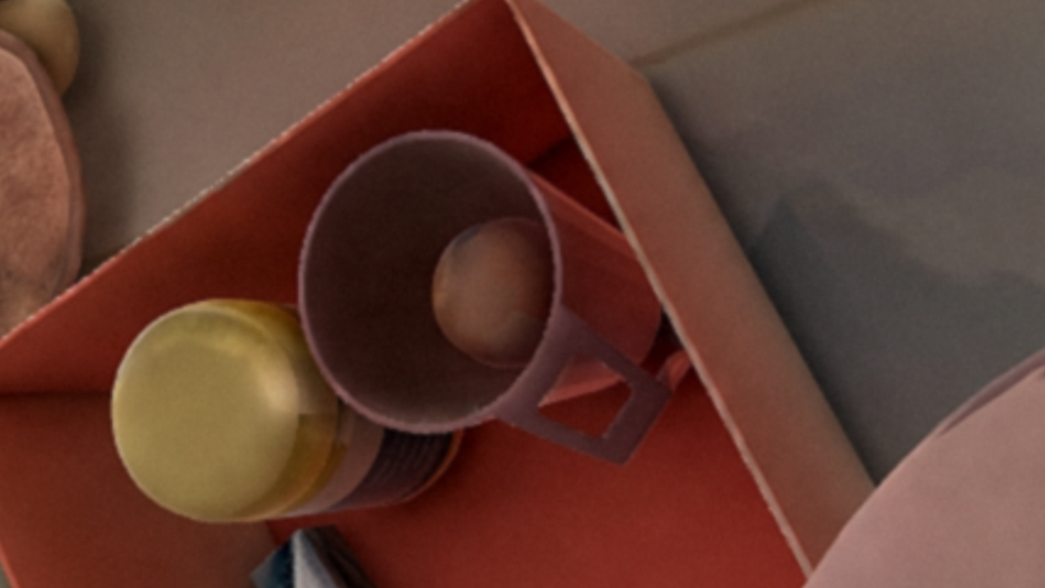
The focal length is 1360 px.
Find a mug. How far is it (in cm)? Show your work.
Pixel: (392, 324)
Edges: (318, 206), (650, 428)
Apparent size = sqrt((650 - 318)**2 + (428 - 206)**2) = 399 px
Physical size ~ 10.4 cm
Distance from the camera = focal length * physical size / apparent size = 1360 * 10.4 / 399 = 35.4 cm
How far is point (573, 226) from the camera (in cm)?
34.6
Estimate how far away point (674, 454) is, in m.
0.42
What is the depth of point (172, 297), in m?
0.41
